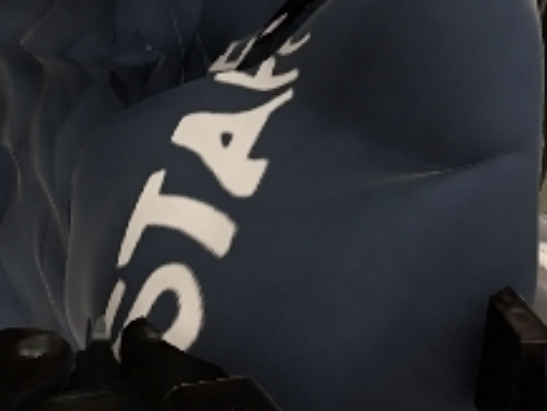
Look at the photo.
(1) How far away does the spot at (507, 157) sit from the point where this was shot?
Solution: 14.8cm
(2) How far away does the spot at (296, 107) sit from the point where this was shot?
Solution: 16.2cm
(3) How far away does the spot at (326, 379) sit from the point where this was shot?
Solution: 11.1cm
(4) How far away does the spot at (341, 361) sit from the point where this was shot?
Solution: 11.2cm
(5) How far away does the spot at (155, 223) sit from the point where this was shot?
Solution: 14.0cm
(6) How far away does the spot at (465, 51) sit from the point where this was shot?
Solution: 14.9cm
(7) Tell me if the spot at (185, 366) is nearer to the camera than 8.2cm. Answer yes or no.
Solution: No
